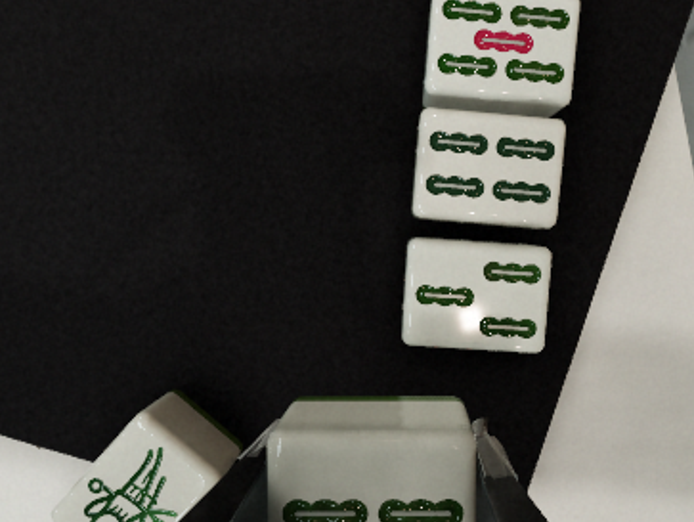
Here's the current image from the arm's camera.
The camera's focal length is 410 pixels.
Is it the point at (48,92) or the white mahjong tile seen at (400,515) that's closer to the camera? The white mahjong tile seen at (400,515)
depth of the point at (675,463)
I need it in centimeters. About 13.9 centimeters
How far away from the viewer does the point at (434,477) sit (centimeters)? About 8.4 centimeters
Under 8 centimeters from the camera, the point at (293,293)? No
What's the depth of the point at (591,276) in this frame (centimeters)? About 13.4 centimeters
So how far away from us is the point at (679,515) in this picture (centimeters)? About 14.1 centimeters
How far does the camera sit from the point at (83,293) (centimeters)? About 16.1 centimeters
